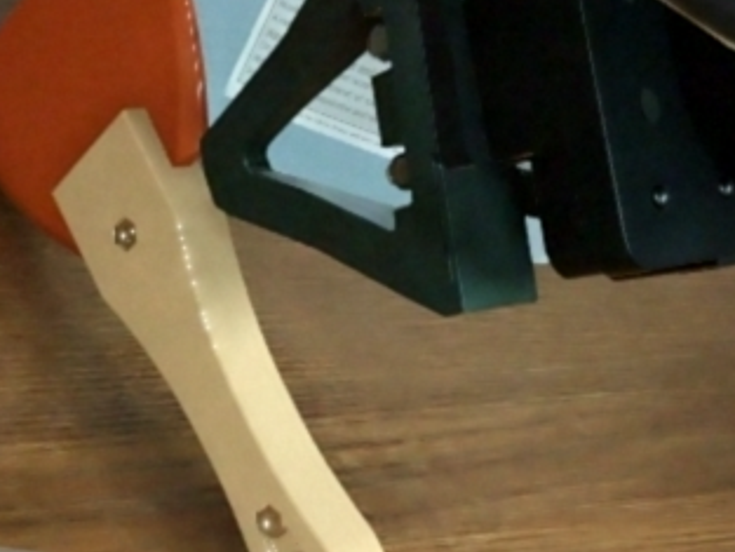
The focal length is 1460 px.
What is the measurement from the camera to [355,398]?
1.255ft

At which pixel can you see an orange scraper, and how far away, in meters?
[69,90], 0.357 meters

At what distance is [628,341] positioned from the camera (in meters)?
0.454

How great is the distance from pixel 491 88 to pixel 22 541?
15.3cm

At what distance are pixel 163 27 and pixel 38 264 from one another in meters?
0.074

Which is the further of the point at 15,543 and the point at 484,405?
the point at 484,405

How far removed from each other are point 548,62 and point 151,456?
0.545 ft

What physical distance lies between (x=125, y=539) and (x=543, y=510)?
0.118 meters

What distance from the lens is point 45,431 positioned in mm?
330

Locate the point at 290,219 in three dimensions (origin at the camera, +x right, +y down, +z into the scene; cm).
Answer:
(-1.4, -1.0, 26.4)

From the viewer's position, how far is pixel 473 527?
0.367m

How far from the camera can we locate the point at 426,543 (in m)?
0.356

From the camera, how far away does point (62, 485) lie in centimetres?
32.1

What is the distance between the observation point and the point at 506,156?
21.6 cm

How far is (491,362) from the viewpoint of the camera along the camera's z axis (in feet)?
1.370

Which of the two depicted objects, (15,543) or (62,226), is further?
(62,226)

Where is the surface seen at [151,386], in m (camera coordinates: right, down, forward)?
(-0.053, 0.027, 0.354)
